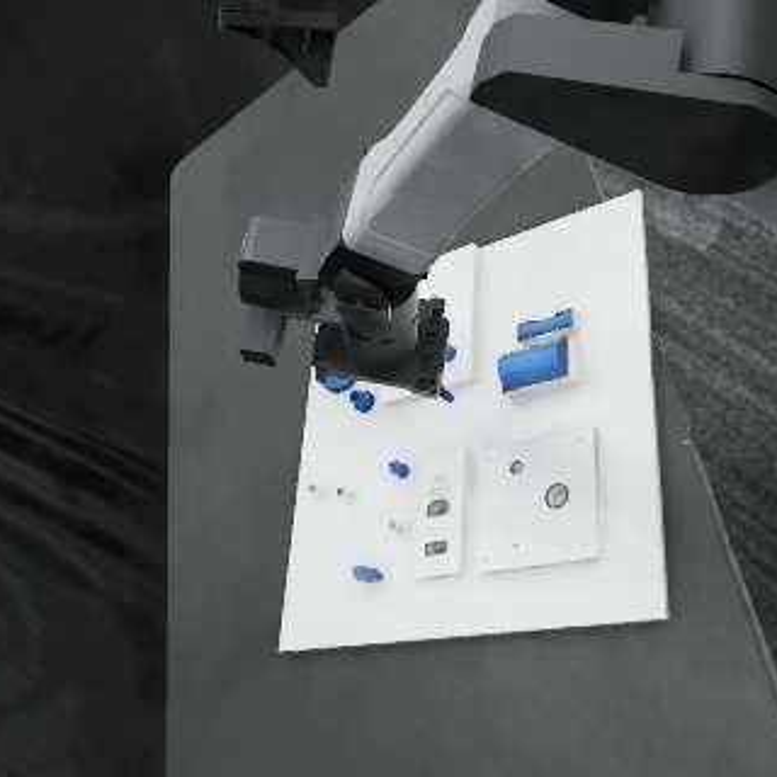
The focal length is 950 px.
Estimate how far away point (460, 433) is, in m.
0.874
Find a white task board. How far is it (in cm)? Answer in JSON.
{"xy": [486, 549], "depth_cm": 79.3}
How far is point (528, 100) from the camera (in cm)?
37.0
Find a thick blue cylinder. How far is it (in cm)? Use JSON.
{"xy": [520, 365], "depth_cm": 81.7}
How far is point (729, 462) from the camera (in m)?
1.492
